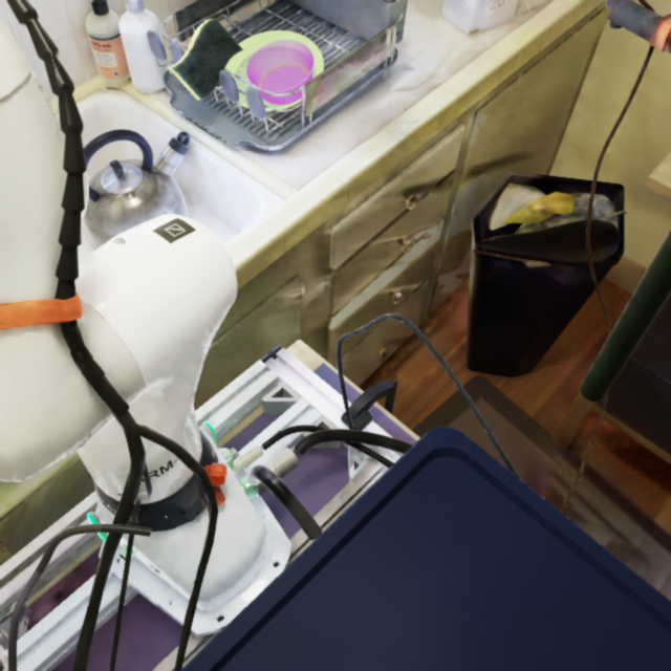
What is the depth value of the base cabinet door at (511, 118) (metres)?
1.7 m

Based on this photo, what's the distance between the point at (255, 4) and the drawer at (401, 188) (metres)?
0.5 m

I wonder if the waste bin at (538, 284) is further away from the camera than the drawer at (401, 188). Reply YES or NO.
YES

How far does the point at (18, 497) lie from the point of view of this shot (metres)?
1.0 m

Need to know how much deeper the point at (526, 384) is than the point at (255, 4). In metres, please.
0.5 m

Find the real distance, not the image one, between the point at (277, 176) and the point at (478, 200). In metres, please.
0.8 m

